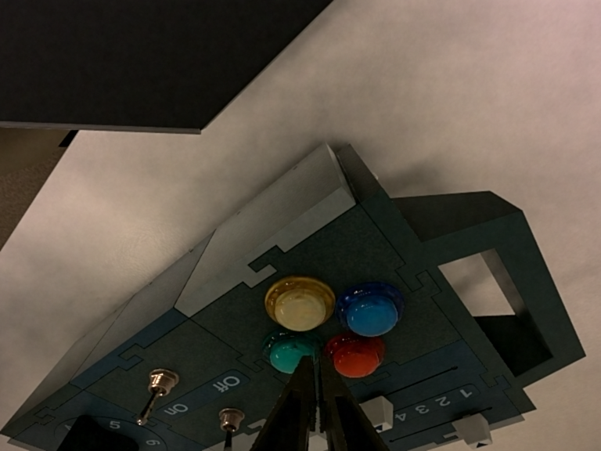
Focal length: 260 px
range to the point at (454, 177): 7.1 inches
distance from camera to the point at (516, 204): 7.5 inches
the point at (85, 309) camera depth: 9.5 inches
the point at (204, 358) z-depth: 5.8 inches
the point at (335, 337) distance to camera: 5.4 inches
